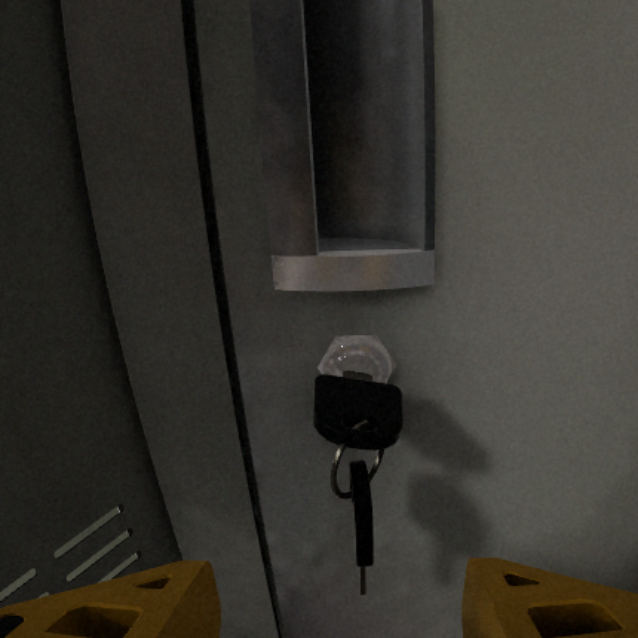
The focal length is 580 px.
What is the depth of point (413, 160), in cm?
13.1
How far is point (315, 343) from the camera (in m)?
0.157
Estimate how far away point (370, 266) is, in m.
0.140
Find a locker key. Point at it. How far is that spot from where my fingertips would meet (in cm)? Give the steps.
Where the fingertips would meet: at (339, 579), depth ≈ 9.5 cm
Locker key: at (377, 422), depth ≈ 13.6 cm
Forward = object depth - fingertip depth = 13.6 - 9.5 = 4.1 cm
Right of the fingertips ≈ 1.0 cm
Down from the fingertips ≈ -2.5 cm
Straight-line distance = √(forward² + right² + down²) = √(4.1² + 1.0² + (-2.5)²) = 4.9 cm
